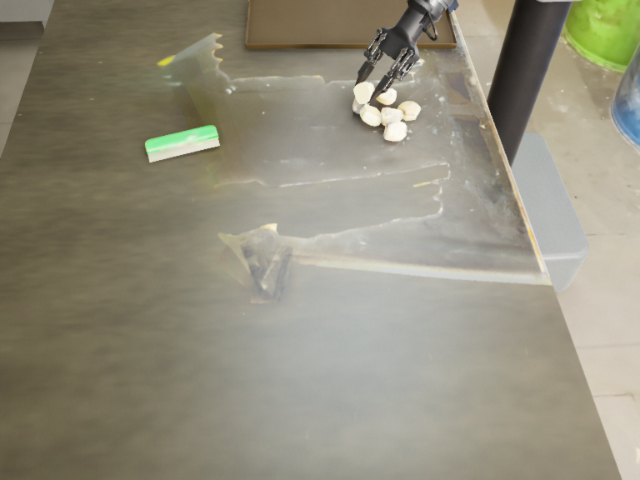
1. Estimate the distance from the camera to the green handled dough scraper seen at column 179, row 141. I need it in meters.
1.14
2. Check whether the distance from the camera to the spot at pixel column 529, row 69 is below 0.7 m. Answer yes or no.
no
3. how far away is the pale rounded chunk seen at column 408, row 109 from the camera in this shot
I need it in meters.
1.19
